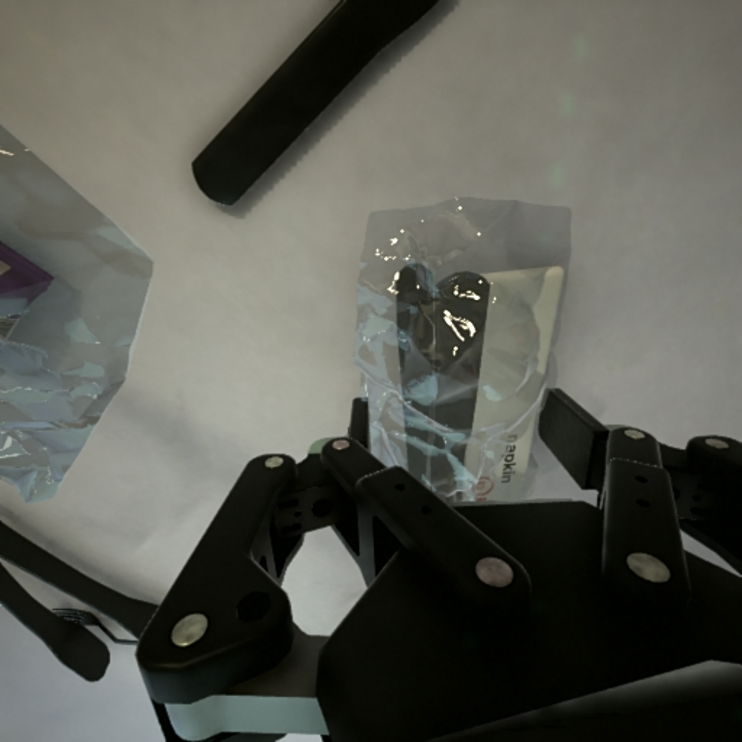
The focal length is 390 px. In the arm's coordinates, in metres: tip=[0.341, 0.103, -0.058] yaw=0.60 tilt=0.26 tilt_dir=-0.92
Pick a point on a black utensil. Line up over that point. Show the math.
Black utensil: at (89, 618)
Spot straight below the gripper: (445, 387)
Offset right in the picture ≈ -0.246 m
Offset up in the picture ≈ -0.194 m
Picture right, in the arm's axes = (cos(yaw), sin(yaw)) = (cos(0.60), sin(0.60)) = (0.825, 0.565)
Picture up, in the arm's axes = (-sin(yaw), cos(yaw)) = (-0.565, 0.825)
Move = offset right · picture right + offset up · picture up = -0.246 · (0.825, 0.565) + (-0.194) · (-0.565, 0.825) = (-0.093, -0.299) m
Target = tip + move = (0.341, 0.103) + (-0.093, -0.299) = (0.248, -0.196) m
Length of the move = √((-0.093)² + (-0.299)²) = 0.313 m
Lined up to begin with (within 0.02 m)? 0.313 ≥ 0.02, so no
